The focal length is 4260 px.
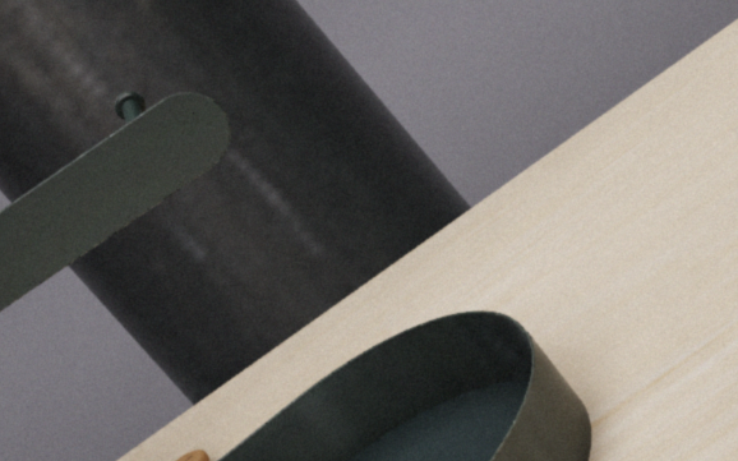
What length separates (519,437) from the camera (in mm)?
1288

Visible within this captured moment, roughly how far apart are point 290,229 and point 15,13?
0.16 metres

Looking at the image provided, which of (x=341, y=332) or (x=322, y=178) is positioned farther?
(x=322, y=178)

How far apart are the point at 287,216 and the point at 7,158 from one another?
125mm

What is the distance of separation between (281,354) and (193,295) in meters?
0.37

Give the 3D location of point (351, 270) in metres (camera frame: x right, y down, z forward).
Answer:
(-0.008, 0.018, 1.887)

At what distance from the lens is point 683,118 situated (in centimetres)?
145.2

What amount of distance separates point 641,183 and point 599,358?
0.10 m

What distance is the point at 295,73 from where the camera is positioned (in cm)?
187.6

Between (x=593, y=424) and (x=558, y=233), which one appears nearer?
(x=593, y=424)

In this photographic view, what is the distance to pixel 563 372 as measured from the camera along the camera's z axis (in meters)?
1.37

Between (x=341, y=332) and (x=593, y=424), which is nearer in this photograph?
(x=593, y=424)

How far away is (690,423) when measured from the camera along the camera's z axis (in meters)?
1.29

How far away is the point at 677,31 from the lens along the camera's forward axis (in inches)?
135.21

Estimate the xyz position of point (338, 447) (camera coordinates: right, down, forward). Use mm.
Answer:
(-10, 72, 1417)

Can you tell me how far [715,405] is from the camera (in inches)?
50.80

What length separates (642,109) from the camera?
1478 millimetres

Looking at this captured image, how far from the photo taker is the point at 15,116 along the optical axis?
184.2 cm

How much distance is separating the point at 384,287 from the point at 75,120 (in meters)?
0.36

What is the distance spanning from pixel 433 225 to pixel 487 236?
1.429 ft

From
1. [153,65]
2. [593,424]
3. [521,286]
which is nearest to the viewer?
[593,424]

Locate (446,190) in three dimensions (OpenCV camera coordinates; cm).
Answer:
(3.5, -1.8, 194.2)

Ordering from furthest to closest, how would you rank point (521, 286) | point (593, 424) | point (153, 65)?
point (153, 65) → point (521, 286) → point (593, 424)
